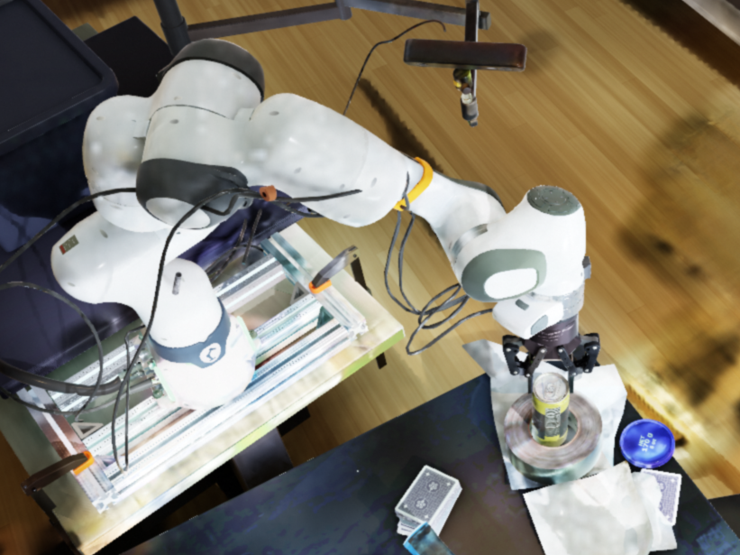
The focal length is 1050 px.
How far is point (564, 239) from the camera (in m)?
1.331
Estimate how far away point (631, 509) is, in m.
1.577
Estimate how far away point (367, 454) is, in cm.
168.4
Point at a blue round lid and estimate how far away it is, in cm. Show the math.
Location: (646, 445)
Edge pixels: (619, 443), (674, 443)
Apparent size = 674 - 619 = 55 px
Actual size: about 8.7 cm
Depth = focal length * actual size / apparent size = 1050 * 8.7 / 55 = 166.1 cm
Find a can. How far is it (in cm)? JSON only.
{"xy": [547, 421], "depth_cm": 158.2}
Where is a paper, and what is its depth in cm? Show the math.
Location: (573, 518)
Edge pixels: (541, 544), (643, 505)
Apparent size = sqrt((643 - 541)^2 + (544 - 505)^2) = 109 px
Actual size: about 16.3 cm
Depth = focal length * actual size / apparent size = 1050 * 16.3 / 109 = 157.0 cm
